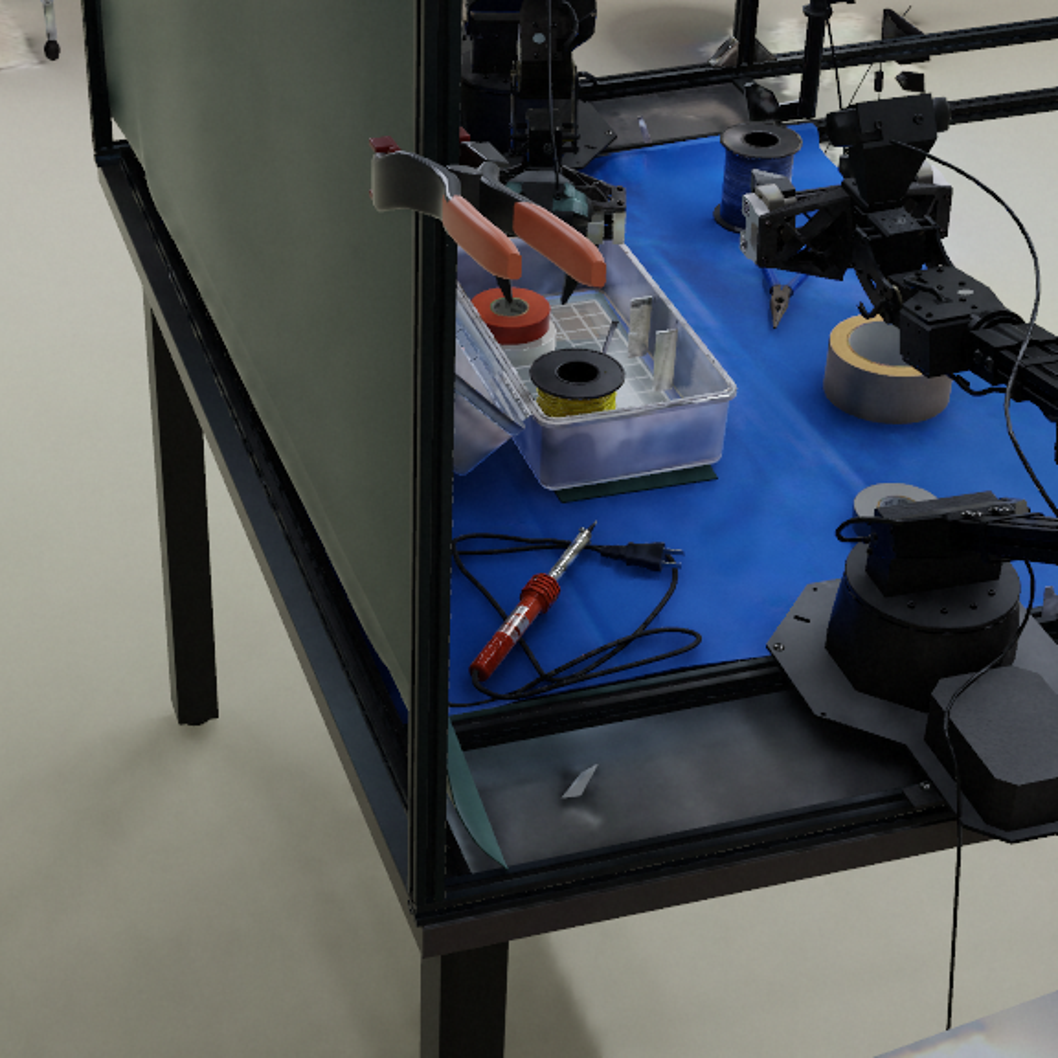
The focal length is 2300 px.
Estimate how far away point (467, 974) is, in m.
1.615
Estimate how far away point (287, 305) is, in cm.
168.0
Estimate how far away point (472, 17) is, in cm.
234.5
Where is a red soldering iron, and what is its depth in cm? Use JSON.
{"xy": [546, 585], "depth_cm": 177.3}
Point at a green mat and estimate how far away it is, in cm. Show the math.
Pixel: (647, 483)
Edges: (557, 497), (714, 471)
Size in the image = sqrt((714 - 557)^2 + (497 - 471)^2) = 159 px
True size: about 13.9 cm
Depth = focal length * true size / size in the image = 2300 * 13.9 / 159 = 201.1 cm
